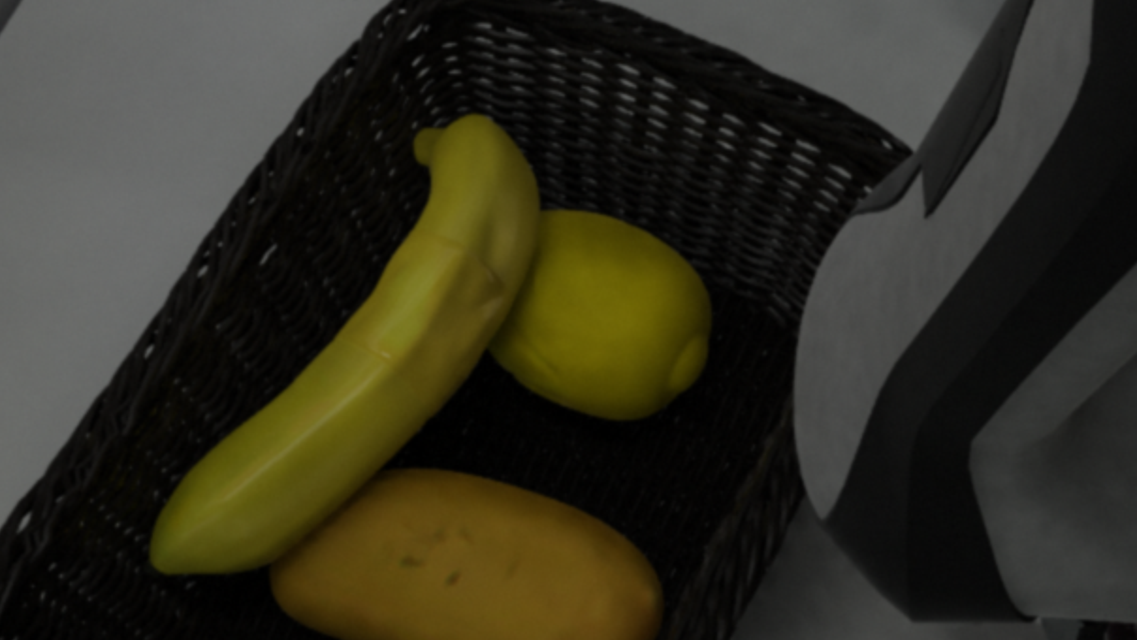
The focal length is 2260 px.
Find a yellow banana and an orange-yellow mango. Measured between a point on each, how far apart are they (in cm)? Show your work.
Yellow banana: at (392, 347), depth ≈ 66.8 cm
Orange-yellow mango: at (475, 605), depth ≈ 65.4 cm
Gap in the image plane ≈ 7.8 cm
Depth gap = 66.8 - 65.4 = 1.4 cm
Straight-line distance = √(gap in the image plane² + depth gap²) = √(7.8² + 1.4²) = 7.9 cm
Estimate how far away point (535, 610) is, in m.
0.653
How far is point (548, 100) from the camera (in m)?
0.758
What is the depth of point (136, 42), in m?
0.840
